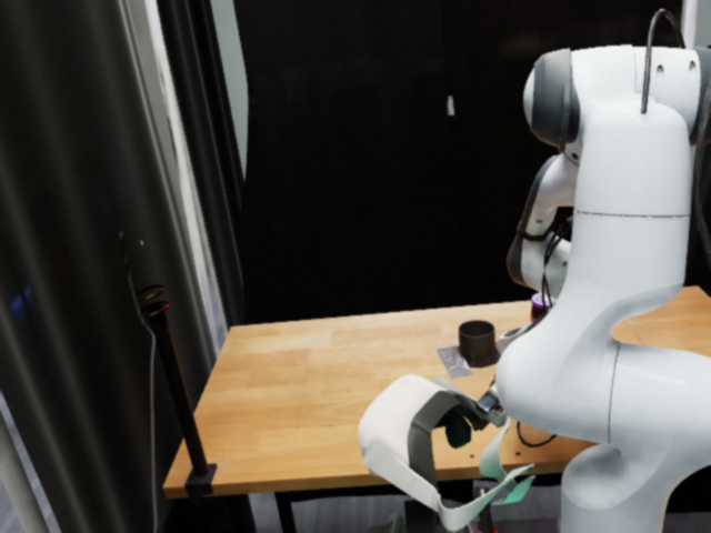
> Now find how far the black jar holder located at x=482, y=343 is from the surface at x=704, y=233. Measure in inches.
It comes to 31.8 in.
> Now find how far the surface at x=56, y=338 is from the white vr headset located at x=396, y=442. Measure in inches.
It comes to 19.8 in.
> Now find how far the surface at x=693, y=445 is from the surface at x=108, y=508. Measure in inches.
It comes to 33.1 in.
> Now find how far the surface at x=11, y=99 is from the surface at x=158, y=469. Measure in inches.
It comes to 29.5 in.
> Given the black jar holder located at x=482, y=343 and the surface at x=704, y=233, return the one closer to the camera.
That would be the surface at x=704, y=233.
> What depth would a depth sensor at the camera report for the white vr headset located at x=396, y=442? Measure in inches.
33.4 in, roughly.
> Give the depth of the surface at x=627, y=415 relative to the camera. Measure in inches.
Maybe 25.3 in.
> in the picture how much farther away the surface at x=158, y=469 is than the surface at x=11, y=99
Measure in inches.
Just about 15.7 in.
